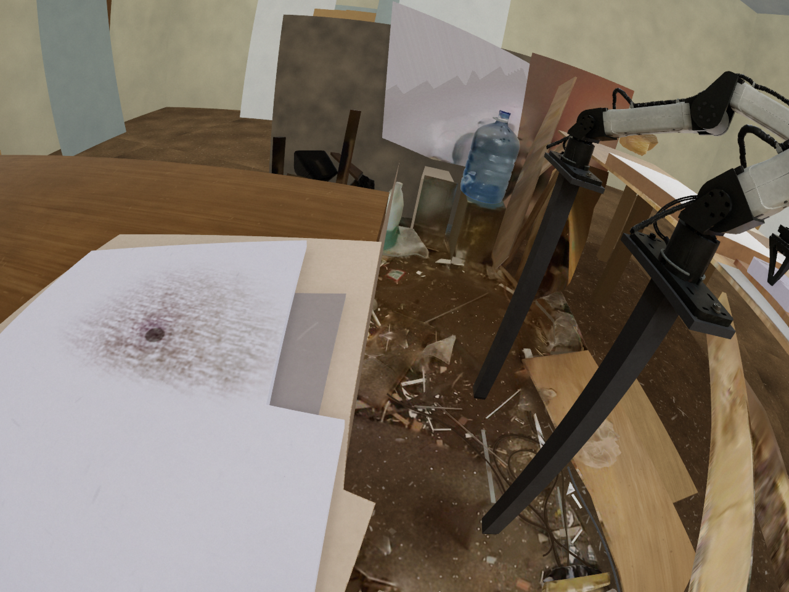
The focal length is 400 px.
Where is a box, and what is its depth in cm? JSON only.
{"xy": [432, 214], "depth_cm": 192.1}
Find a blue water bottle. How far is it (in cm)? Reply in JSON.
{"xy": [489, 158], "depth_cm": 161.0}
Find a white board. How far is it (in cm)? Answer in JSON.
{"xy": [656, 190], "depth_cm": 79.0}
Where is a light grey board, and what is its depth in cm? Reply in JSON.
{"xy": [781, 323], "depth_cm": 40.8}
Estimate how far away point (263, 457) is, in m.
0.121
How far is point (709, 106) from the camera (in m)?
0.476
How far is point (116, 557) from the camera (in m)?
0.078
